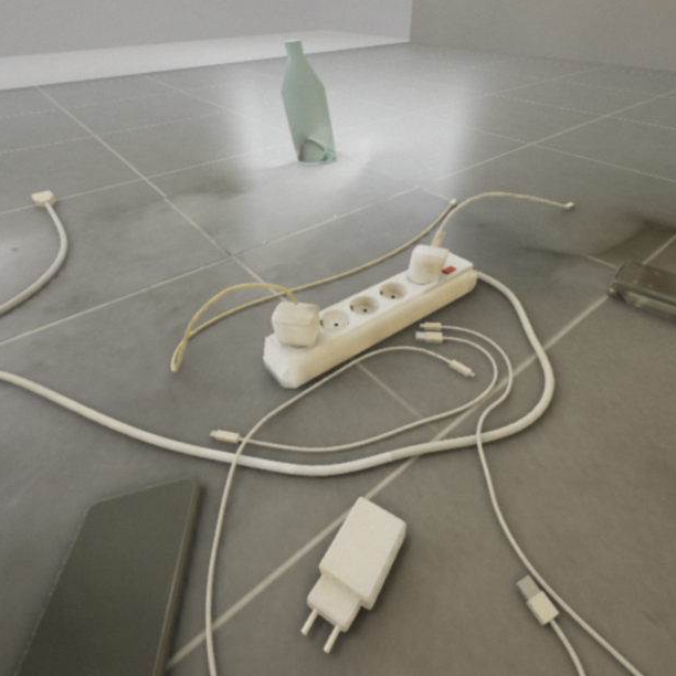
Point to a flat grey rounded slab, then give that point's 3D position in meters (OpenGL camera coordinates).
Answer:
(118, 553), at (-0.166, -0.164, -0.278)

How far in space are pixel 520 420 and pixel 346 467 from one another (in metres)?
0.180

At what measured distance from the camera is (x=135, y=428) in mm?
369

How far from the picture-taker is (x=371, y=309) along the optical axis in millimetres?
470

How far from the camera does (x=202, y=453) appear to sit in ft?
1.124

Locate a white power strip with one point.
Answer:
(394,305)

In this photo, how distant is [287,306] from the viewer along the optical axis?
383mm

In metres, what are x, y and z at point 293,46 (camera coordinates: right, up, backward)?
(-0.092, 0.607, -0.804)

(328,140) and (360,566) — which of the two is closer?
(360,566)

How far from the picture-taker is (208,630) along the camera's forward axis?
0.247 m

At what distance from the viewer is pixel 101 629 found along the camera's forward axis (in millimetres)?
243

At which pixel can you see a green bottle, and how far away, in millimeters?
[304,91], 833 millimeters

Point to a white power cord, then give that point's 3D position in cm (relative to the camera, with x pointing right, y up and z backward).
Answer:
(59, 398), at (-29.4, -6.5, -39.7)

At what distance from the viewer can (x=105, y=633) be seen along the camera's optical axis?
24.2 cm

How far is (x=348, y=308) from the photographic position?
44.8 centimetres

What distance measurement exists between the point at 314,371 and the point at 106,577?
9.64 inches

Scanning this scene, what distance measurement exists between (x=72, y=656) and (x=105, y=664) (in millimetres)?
24

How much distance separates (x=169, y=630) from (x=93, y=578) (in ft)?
0.236

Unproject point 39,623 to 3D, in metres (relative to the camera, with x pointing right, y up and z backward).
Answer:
(-0.202, -0.194, -0.248)

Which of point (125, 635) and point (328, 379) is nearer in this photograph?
point (125, 635)

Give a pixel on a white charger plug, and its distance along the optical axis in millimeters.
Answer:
(345, 576), 250 millimeters

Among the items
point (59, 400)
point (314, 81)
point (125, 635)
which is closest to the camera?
point (125, 635)
